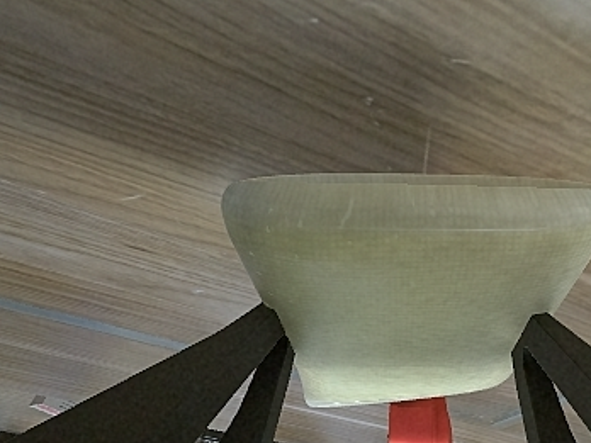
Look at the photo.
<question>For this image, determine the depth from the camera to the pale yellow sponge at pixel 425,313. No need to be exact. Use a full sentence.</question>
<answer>The camera is 0.09 meters from the pale yellow sponge at pixel 425,313.</answer>
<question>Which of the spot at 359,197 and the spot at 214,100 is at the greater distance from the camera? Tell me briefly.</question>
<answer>It's the spot at 214,100.</answer>
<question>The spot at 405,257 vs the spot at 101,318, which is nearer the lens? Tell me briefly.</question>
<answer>I'd say the spot at 405,257.</answer>
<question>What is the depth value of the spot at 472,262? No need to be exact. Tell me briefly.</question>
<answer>Its depth is about 0.07 meters.</answer>
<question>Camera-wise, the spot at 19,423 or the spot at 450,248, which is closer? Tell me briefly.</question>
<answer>The spot at 450,248, I think.</answer>
